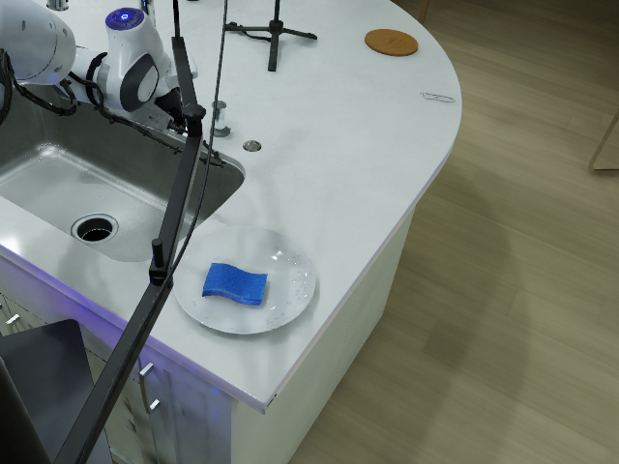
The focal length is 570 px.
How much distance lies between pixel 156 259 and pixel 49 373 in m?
0.616

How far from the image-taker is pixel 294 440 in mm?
1736

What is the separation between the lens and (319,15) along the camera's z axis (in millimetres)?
2023

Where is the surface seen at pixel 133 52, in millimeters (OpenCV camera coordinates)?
(-311, -318, 1010)

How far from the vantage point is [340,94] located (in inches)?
64.96

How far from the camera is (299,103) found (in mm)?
1590

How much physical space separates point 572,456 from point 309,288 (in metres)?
1.375

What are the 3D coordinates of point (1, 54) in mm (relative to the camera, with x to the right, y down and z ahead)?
(-363, -209, 672)

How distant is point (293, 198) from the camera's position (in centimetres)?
129.8

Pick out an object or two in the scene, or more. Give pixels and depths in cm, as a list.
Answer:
- black tripod [273,28]: 177.9 cm
- blue sponge [242,287]: 106.0 cm
- round trivet [385,37]: 192.6 cm

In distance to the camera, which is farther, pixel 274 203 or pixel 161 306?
pixel 274 203

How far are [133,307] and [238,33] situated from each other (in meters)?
1.145

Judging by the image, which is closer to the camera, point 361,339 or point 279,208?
point 279,208

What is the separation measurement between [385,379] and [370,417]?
16.3cm

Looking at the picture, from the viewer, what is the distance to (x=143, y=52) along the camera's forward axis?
3.376ft

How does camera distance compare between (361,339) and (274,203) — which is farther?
(361,339)

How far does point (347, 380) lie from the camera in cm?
204.0

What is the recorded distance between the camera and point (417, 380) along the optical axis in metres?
2.068
